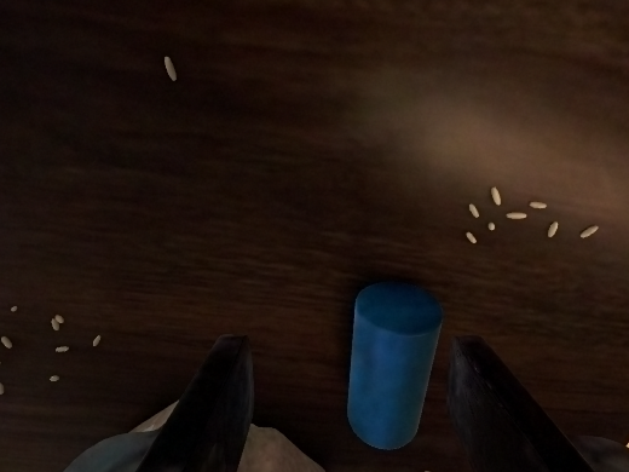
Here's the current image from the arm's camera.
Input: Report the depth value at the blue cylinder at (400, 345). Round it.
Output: ~0.10 m.
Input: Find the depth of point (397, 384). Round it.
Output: ~0.11 m.
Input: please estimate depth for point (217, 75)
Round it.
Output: ~0.10 m.
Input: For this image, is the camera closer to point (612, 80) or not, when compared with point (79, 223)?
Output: Yes.
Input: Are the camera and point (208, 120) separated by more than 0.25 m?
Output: No.
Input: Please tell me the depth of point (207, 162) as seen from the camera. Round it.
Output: ~0.11 m.
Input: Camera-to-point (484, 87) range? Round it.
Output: ~0.10 m.
